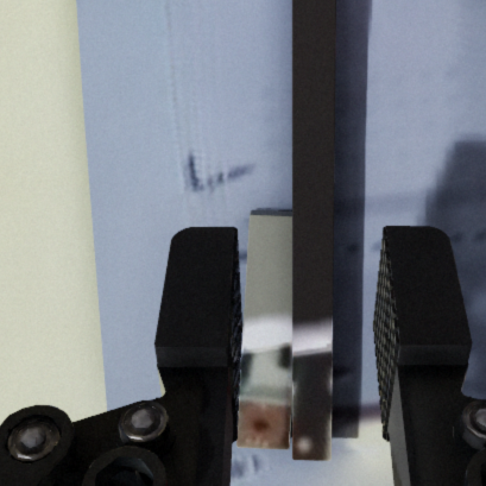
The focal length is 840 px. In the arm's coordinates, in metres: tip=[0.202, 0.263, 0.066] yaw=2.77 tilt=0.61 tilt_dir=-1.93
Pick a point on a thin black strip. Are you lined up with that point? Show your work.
Thin black strip: pixel (285, 334)
Going straight down, the gripper lands at: (302, 226)
Offset right in the picture ≈ -0.003 m
Offset up in the picture ≈ -0.022 m
Picture right, in the arm's axes = (cos(yaw), sin(yaw)) = (cos(2.77), sin(2.77)) = (-0.932, 0.363)
Picture up, in the arm's axes = (-sin(yaw), cos(yaw)) = (-0.363, -0.932)
Move = offset right × picture right + offset up × picture up = -0.003 × (-0.932, 0.363) + (-0.022) × (-0.363, -0.932) = (0.011, 0.019) m
Target = tip + move = (0.202, 0.263) + (0.011, 0.019) = (0.213, 0.282) m
Distance to move = √(0.011² + 0.019²) = 0.022 m
Lined up (within 0.02 m)? 0.022 ≥ 0.02, so no
